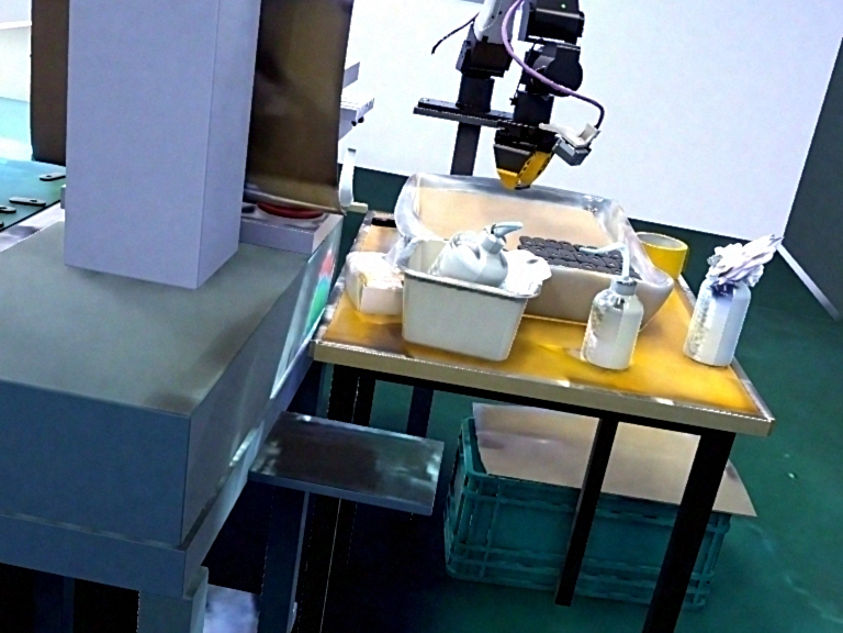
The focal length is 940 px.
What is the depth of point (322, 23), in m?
1.002
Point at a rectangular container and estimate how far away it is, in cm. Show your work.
Pixel: (442, 304)
Edges: (404, 280), (516, 330)
Apparent size = sqrt((516 - 404)^2 + (330 - 280)^2) = 123 px
Real size: about 14.1 cm
Depth = focal length * real size / apparent size = 940 * 14.1 / 123 = 107.8 cm
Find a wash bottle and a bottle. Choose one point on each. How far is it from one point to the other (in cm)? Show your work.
Wash bottle: pixel (604, 326), depth: about 111.8 cm
Bottle: pixel (704, 339), depth: about 119.2 cm
Offset across the image: about 14.2 cm
Depth offset = 119.2 - 111.8 = 7.4 cm
Total distance = sqrt(offset across the image^2 + depth offset^2) = sqrt(14.2^2 + 7.4^2) = 16.0 cm
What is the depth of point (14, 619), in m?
1.590
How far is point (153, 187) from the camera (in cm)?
90.7
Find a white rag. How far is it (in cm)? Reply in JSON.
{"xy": [735, 264], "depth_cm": 115.3}
